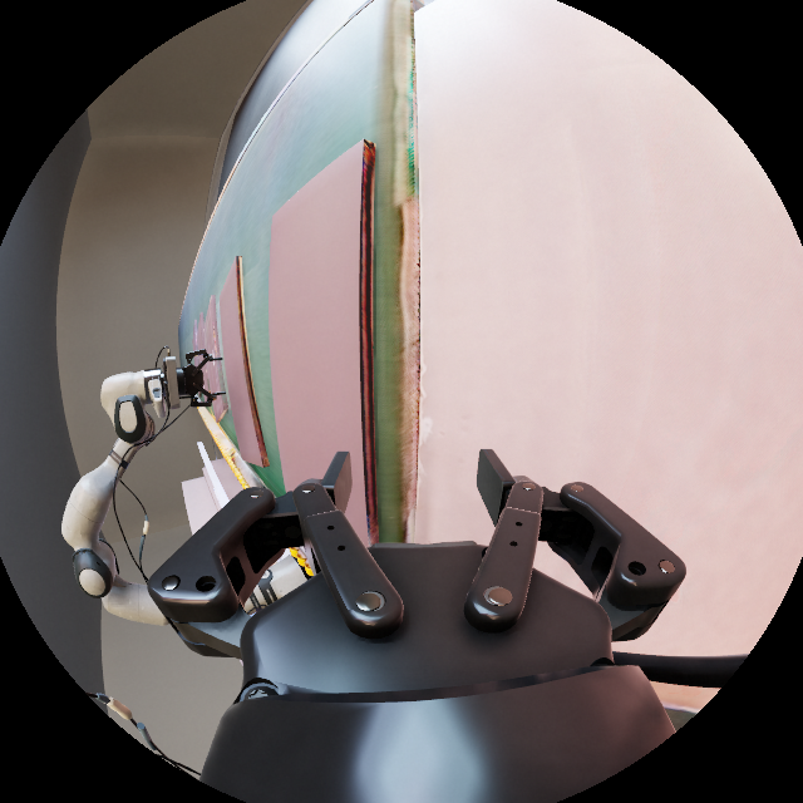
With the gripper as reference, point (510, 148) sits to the right.
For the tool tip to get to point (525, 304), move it 106 millimeters right, 96 millimeters up and 119 millimeters forward.
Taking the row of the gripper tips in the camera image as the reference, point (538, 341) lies above it.
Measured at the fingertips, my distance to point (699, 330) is 232 millimeters.
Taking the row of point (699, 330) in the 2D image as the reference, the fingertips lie below it.
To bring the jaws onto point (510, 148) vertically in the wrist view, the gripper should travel 266 millimeters up.
